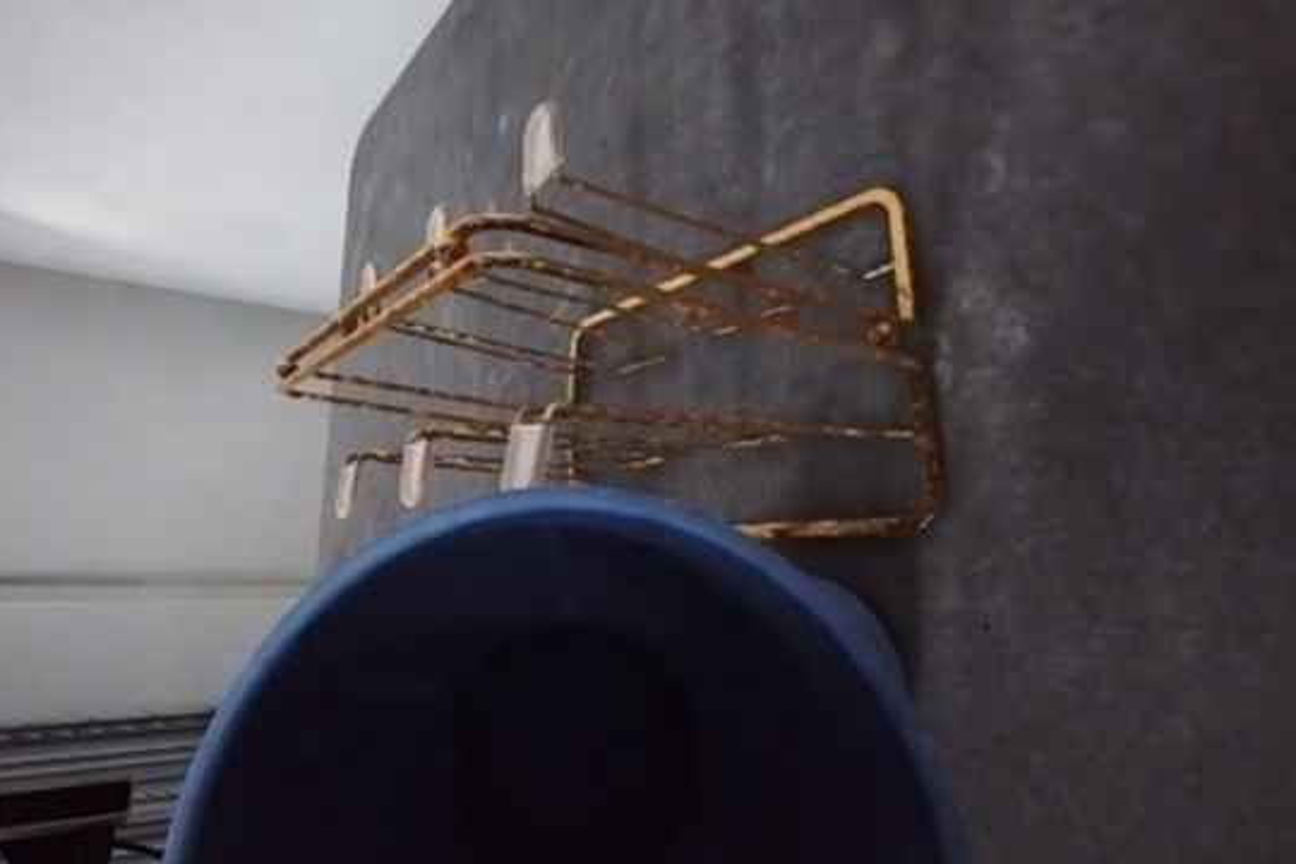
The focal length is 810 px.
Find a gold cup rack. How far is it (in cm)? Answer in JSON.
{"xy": [522, 447], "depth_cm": 23.5}
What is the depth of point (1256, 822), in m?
0.195
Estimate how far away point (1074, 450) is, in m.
0.242
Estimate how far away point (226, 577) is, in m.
1.461
